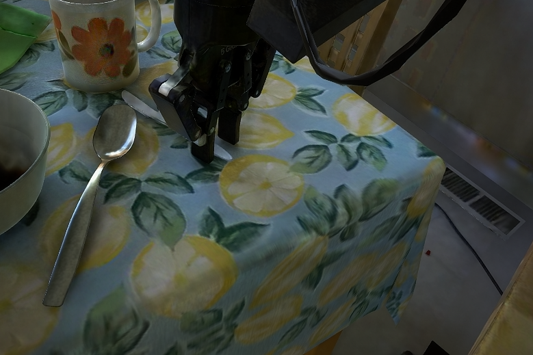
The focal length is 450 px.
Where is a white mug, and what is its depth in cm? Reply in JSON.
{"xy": [107, 16], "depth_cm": 43.8}
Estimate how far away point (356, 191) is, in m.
0.404
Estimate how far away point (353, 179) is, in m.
0.416
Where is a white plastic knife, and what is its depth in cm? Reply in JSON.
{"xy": [133, 100], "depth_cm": 47.8}
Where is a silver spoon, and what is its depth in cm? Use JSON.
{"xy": [115, 146], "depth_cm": 42.4}
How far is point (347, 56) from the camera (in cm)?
93.9
